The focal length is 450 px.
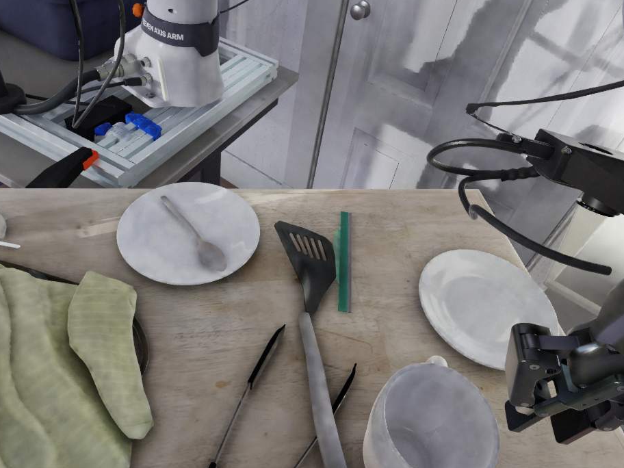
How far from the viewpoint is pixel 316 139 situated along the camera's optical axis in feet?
5.144

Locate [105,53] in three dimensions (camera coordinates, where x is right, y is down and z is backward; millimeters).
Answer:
(-450, -394, -972)

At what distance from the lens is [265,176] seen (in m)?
1.843

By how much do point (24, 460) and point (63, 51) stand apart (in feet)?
2.734

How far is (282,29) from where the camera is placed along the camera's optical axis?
141.1cm

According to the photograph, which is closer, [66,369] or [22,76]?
[66,369]

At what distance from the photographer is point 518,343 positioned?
0.878 feet

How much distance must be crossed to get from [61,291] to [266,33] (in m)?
1.227

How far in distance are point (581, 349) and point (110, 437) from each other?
0.354 m

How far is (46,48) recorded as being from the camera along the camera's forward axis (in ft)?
3.039

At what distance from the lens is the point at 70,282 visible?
49.7 centimetres

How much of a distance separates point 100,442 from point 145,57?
1.999ft

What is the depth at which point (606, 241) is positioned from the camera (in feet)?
2.099

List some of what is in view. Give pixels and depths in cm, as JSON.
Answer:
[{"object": "white mug", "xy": [425, 415], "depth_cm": 42.4}, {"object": "spoon", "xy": [208, 250], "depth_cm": 54.8}, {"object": "white plate", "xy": [473, 300], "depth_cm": 56.9}, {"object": "black slotted turner", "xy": [315, 276], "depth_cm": 53.6}]

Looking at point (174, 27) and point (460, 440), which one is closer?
point (460, 440)

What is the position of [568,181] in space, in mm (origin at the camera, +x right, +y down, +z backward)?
(144, -29, -254)

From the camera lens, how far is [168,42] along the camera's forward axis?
2.351 feet

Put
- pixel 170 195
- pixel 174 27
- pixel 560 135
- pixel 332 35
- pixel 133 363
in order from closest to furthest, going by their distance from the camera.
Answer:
pixel 560 135 < pixel 133 363 < pixel 170 195 < pixel 174 27 < pixel 332 35
